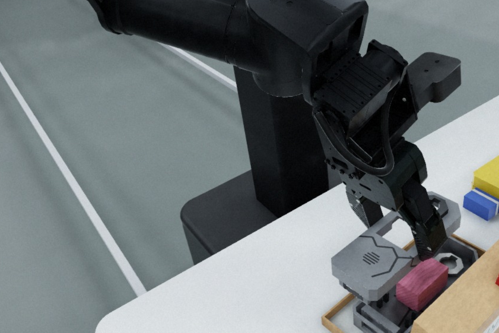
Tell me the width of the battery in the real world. 0.036m
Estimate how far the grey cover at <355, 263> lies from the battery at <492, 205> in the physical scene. 0.275m
